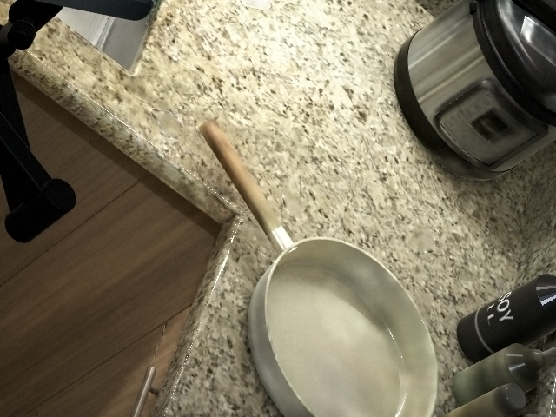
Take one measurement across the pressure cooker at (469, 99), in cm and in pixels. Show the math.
True size: about 24.1 cm
Endpoints: (425, 26), (511, 168)
Size in pixels = sqrt((511 - 425)^2 + (168 - 26)^2) = 166 px
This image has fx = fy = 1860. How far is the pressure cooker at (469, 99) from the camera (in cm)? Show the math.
Depth = focal length * true size / size in pixels = 1860 * 24.1 / 166 = 270.0 cm
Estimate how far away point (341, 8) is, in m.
2.714
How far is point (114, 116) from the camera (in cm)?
230.7
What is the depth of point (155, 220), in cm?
246.2
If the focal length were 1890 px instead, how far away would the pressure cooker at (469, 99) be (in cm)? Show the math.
Depth = focal length * true size / size in pixels = 1890 * 24.1 / 166 = 274.4 cm
